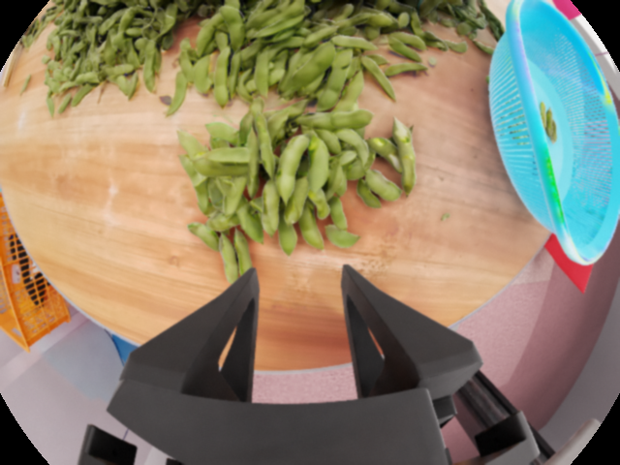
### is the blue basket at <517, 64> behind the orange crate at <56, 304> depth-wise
no

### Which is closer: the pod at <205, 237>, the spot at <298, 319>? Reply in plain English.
Checking the pod at <205, 237> against the spot at <298, 319>, the one with less depth is the pod at <205, 237>.

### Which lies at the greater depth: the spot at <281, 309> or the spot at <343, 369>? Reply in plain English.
Of the spot at <281, 309> and the spot at <343, 369>, the one with the larger depth is the spot at <343, 369>.

